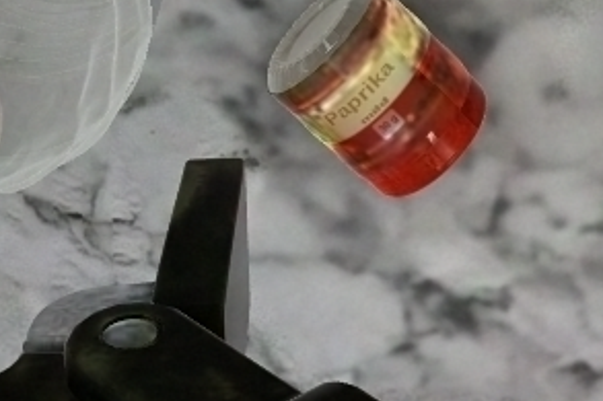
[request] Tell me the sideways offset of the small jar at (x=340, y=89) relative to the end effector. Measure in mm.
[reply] left by 26 millimeters
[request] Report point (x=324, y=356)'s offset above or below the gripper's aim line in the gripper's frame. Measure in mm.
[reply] down by 171 millimeters
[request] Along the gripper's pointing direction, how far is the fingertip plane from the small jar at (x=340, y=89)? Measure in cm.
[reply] about 17.1 centimeters
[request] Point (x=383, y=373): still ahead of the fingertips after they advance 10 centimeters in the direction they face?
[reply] yes
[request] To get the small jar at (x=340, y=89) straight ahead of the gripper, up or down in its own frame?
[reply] down
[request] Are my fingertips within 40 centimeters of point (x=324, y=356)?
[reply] yes
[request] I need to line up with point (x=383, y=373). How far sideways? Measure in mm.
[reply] left by 11 millimeters
